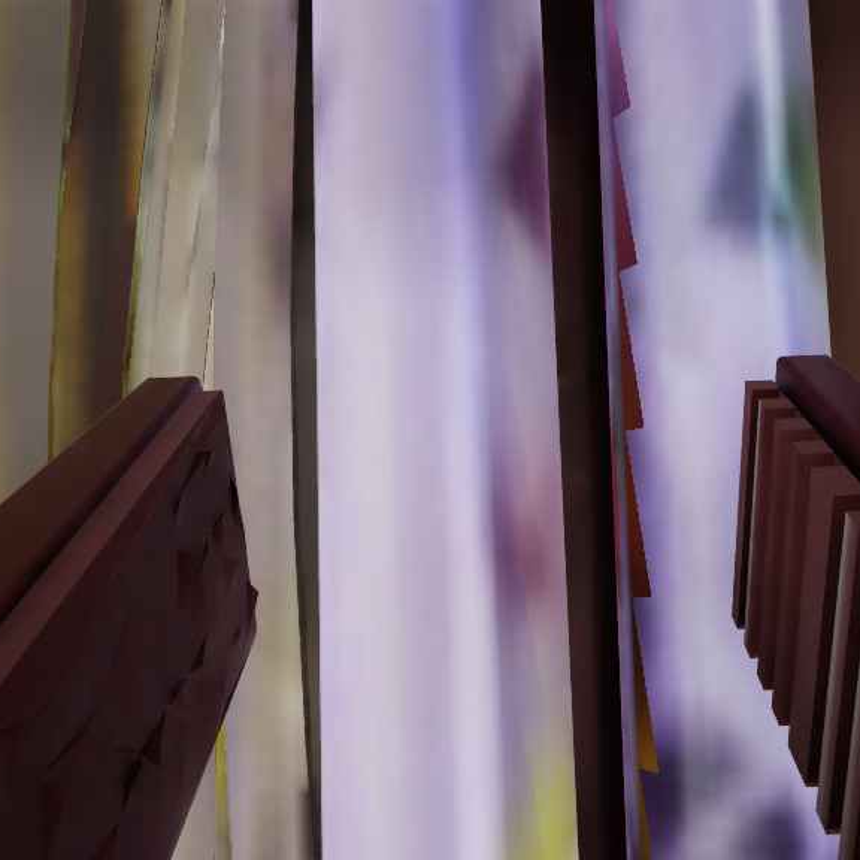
Need to know: does aligning with the beige strip near (23,54) require a leftward move of the jaws? True or false? True
How much further along its pointing direction must the tool tip go to reach the level of the beige strip near (23,54)? (Unit: cm) 7.7
Is the gripper more to the left than the spot at pixel (581,124) is? True or false? True
left/right distance from the fingertips to the spot at pixel (547,539)
(Unit: cm) Count right as positive. 0.6
